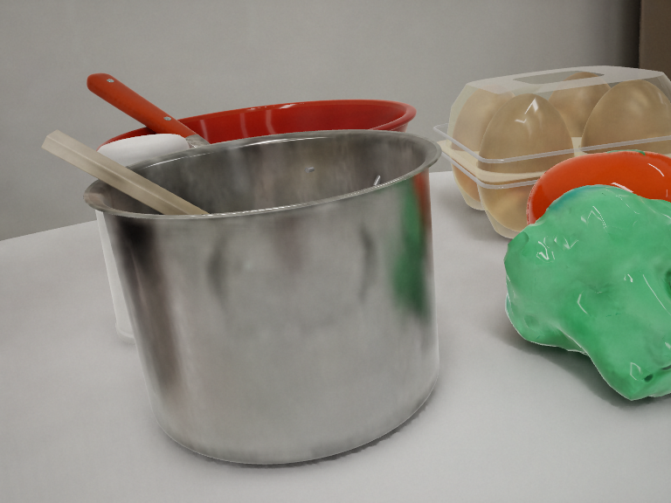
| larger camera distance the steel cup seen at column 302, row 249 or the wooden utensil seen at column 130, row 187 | The wooden utensil |
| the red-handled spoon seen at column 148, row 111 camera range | 0.358 metres |
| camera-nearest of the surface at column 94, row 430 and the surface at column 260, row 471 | The surface at column 260, row 471 |
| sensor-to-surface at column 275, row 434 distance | 0.154 metres |
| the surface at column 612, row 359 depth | 0.164 metres |
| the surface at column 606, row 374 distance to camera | 0.165 metres |
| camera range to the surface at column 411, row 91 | 0.713 metres |
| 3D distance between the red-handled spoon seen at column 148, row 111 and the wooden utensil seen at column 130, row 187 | 0.201 metres |
